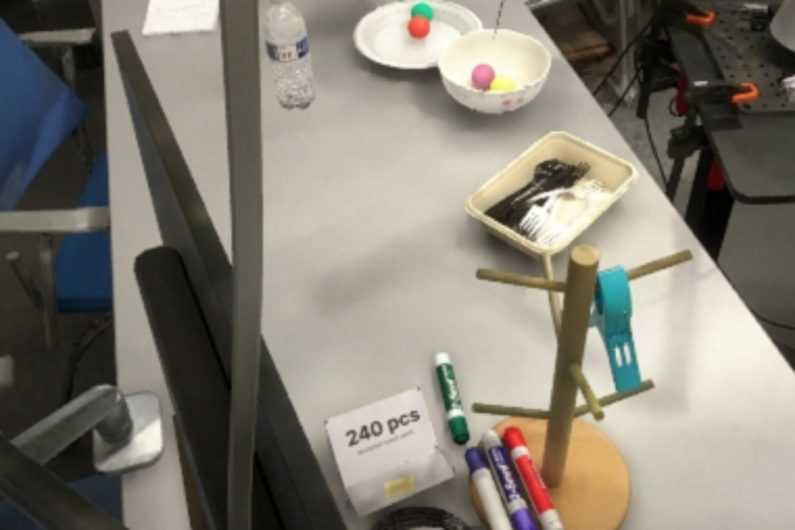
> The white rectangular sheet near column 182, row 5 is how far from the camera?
166.2 centimeters
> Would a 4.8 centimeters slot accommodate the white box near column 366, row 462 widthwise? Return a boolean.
false
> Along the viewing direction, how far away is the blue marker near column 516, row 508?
87.0 centimeters
